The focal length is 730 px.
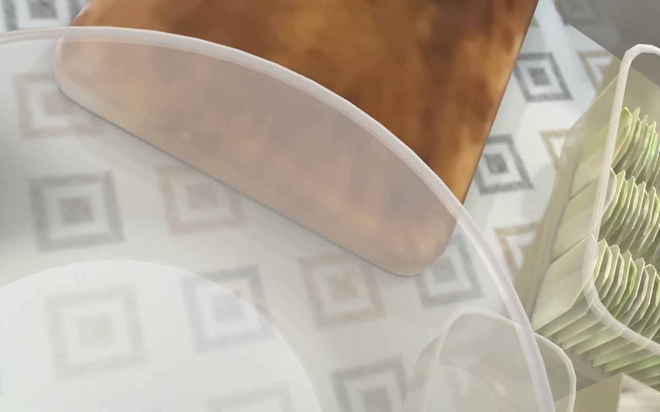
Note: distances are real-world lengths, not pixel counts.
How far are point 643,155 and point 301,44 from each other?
17.2 cm

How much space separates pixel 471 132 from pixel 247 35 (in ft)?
0.382

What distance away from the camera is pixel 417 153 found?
0.339 m

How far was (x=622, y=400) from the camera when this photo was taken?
0.289m

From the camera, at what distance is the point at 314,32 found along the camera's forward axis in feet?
1.151

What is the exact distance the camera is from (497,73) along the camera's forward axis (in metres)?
0.377

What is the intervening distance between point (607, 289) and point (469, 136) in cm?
9.9

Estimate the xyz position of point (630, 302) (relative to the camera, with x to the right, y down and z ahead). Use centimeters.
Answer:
(12.4, 4.0, 30.1)

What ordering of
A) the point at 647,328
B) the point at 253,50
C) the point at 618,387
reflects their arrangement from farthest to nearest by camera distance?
the point at 253,50 → the point at 647,328 → the point at 618,387

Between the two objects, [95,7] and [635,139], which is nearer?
[95,7]

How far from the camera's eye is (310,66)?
1.119ft

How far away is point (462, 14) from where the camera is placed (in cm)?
38.8

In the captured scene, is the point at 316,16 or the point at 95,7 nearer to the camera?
the point at 95,7

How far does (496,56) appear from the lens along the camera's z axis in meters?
0.383

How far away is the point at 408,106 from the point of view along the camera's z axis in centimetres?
34.9

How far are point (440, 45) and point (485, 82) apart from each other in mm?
30

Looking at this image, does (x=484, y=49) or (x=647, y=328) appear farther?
(x=484, y=49)

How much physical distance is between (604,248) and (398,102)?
0.378 feet

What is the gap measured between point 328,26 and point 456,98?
7.2cm

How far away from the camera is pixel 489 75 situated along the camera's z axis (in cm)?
37.5

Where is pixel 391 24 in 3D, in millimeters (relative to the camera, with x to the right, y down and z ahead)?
(31, -92, 369)

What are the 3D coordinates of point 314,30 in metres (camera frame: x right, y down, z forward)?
(-0.007, -0.084, 0.351)

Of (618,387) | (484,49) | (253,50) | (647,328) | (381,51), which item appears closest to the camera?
(618,387)
